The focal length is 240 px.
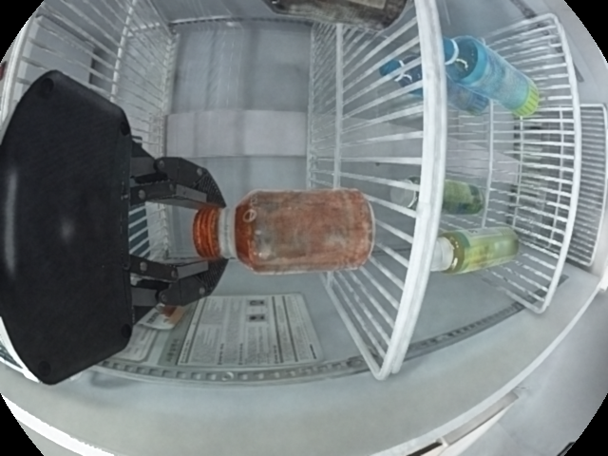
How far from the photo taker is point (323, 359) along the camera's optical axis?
0.20 metres

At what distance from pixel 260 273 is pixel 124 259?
0.365 ft

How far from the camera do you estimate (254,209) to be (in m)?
0.15

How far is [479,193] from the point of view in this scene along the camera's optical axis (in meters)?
0.32

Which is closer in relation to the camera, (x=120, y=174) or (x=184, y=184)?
(x=120, y=174)

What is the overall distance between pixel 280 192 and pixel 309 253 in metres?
0.05

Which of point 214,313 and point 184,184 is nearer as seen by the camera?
point 184,184

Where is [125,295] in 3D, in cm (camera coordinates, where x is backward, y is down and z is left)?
(-6.1, 2.3, 5.9)

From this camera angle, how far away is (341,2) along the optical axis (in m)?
0.10

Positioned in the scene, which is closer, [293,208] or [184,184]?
[184,184]

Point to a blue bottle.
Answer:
(492, 68)

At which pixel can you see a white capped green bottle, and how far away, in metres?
(485, 242), 0.238 metres

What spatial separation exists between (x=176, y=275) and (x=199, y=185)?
61mm

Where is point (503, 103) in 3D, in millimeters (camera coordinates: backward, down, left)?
(-207, -166, -265)

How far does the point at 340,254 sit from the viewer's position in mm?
162

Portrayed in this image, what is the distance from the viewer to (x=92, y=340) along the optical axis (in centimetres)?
4.3

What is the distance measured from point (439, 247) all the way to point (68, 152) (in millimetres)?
294

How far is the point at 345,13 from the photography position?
0.11 meters

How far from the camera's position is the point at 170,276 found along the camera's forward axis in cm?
10.7
